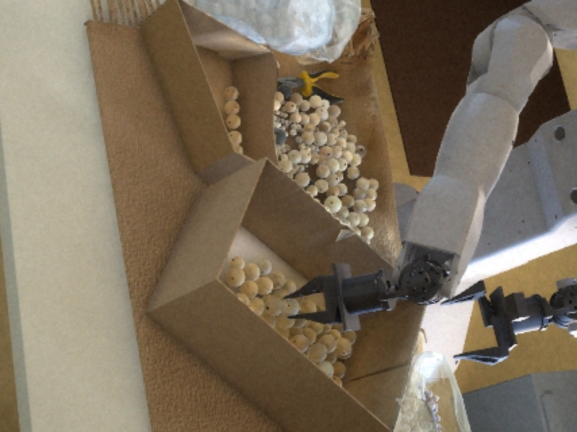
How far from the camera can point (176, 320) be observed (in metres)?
1.83

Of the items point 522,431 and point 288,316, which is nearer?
point 288,316

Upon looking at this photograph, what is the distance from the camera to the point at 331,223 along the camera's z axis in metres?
1.96

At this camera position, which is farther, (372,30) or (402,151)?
(402,151)

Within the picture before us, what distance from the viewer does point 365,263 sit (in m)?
2.01

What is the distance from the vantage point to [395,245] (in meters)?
2.29

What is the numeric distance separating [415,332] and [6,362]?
96.7 cm

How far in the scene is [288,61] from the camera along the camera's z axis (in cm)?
225.3

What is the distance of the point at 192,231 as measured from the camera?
191.3cm

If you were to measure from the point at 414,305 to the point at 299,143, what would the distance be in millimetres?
371

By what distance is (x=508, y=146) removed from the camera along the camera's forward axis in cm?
190.7

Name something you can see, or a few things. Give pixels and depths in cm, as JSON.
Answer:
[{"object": "brown fringed cloth", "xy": [137, 145], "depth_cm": 194.6}, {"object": "cardboard box", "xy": [195, 64], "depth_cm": 195.8}]

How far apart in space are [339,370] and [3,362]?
0.84 metres

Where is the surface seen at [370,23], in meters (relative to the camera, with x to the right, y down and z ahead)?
(0.160, -0.374, 2.411)

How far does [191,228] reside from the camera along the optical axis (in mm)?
1925

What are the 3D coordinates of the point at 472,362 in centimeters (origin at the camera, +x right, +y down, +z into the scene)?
(52.8, 42.1, 356.5)

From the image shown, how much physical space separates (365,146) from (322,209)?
41.3 centimetres

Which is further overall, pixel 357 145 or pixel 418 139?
pixel 418 139
